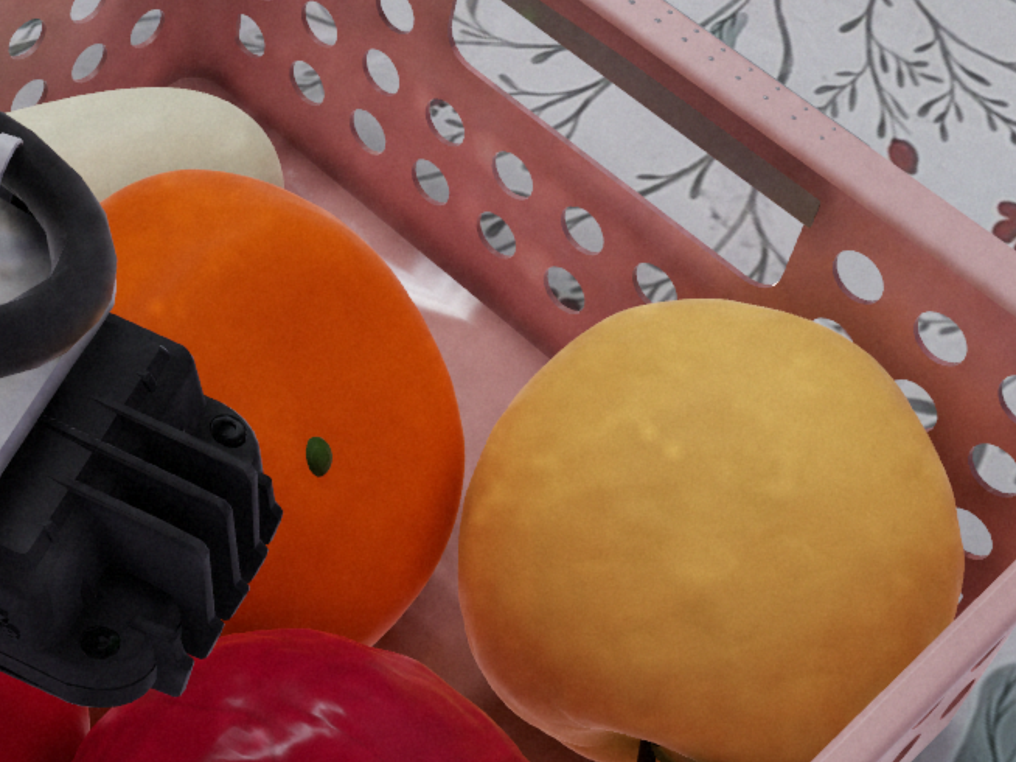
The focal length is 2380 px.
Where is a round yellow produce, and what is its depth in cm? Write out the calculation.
Position in the image: (693, 546)
Endpoints: (520, 718), (879, 365)
Size in the image = √((879 − 520)² + (718 − 365)²) = 503 px
True size ≈ 7.6 cm
Distance from the camera = focal length × true size ÷ size in the image = 2380 × 7.6 ÷ 503 = 36.0 cm
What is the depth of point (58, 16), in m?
0.444
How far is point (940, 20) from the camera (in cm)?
51.7
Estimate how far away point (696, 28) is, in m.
0.389
